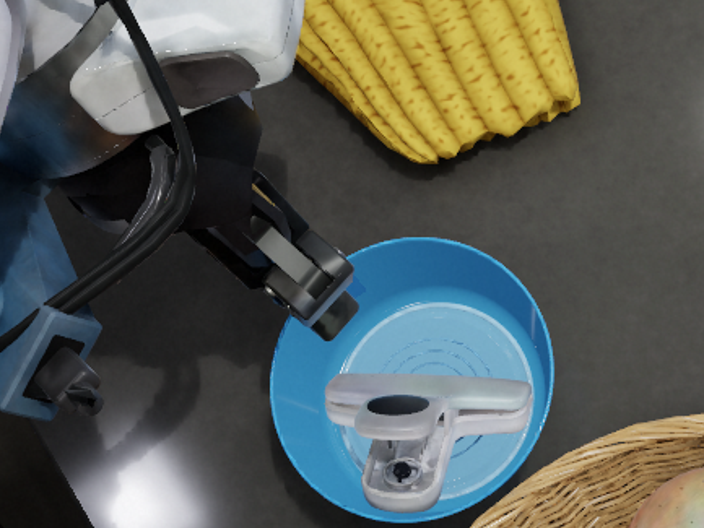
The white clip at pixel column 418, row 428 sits 59.9 centimetres from the camera.
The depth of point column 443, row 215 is 71.4 centimetres.
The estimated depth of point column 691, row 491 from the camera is 57.3 centimetres.
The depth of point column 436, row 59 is 70.3 centimetres.
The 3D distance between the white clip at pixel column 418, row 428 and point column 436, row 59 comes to 18.8 centimetres.
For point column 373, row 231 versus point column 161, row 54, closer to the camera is point column 161, row 54.
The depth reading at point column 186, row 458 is 70.8 centimetres.
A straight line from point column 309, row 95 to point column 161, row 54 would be 28.3 centimetres long.
